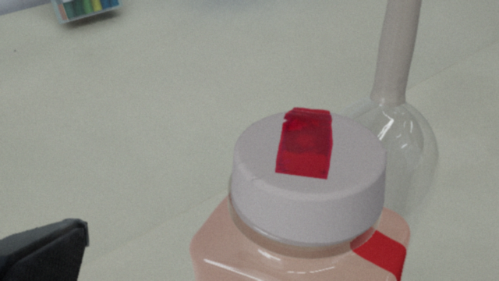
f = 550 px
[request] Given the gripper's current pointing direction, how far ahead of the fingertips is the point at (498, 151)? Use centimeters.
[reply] 28.7 cm along the approach axis.
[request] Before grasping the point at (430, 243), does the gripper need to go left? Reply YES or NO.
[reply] NO
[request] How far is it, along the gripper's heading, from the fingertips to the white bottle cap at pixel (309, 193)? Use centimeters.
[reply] 1.7 cm along the approach axis.
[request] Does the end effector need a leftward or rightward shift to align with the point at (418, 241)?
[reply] Right, judging by the image.
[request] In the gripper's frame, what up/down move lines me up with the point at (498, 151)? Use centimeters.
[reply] The TCP, moving up or down in the end effector's frame to center on the point at (498, 151), needs to go 11.8 cm down.
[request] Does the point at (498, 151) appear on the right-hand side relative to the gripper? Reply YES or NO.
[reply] YES
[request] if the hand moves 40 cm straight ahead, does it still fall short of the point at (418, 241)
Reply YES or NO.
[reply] NO
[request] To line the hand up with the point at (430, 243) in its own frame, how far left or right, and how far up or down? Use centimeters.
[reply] The gripper should go 9.4 cm right and 13.6 cm down.
